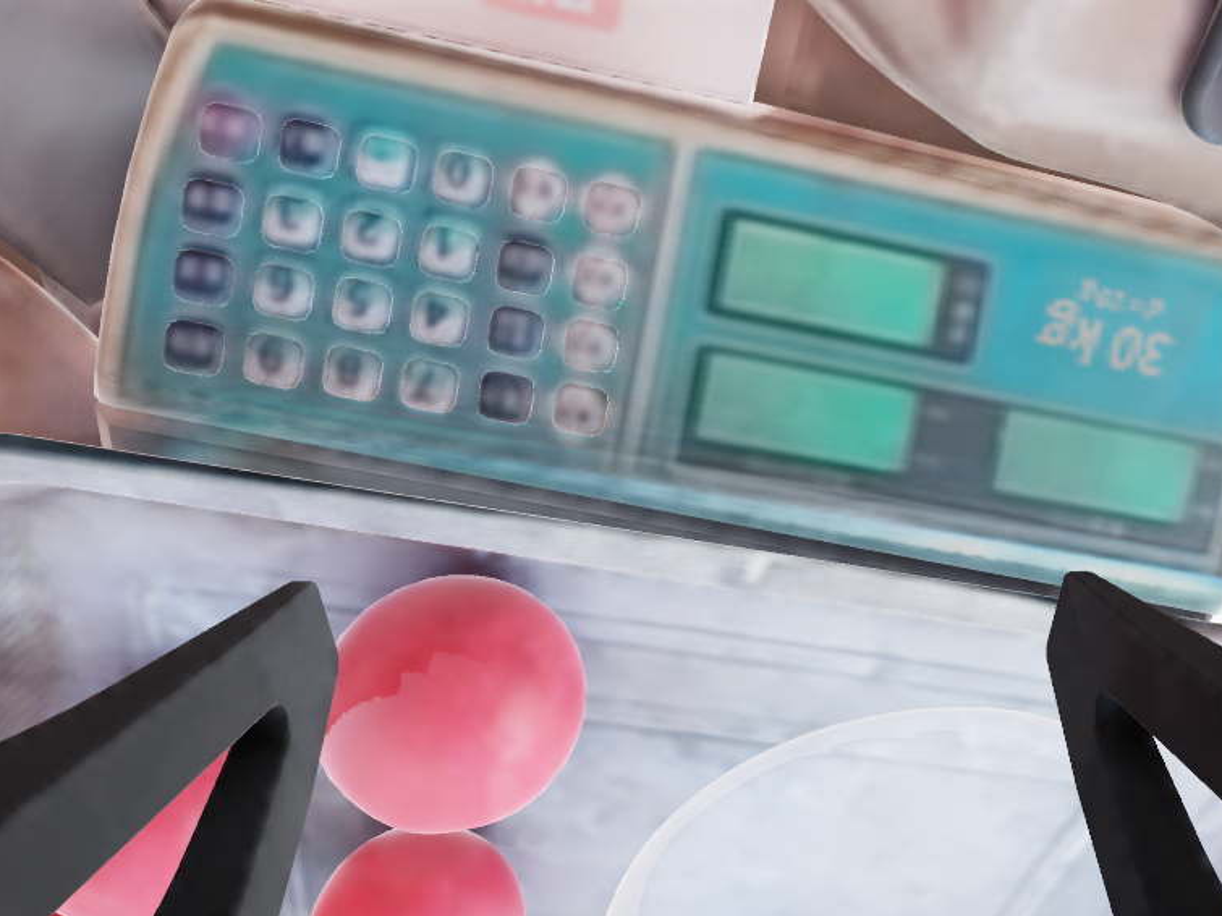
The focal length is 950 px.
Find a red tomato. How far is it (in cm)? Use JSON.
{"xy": [428, 685], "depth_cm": 18.5}
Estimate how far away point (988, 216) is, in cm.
24.1
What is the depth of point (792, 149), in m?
0.234
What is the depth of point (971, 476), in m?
0.249
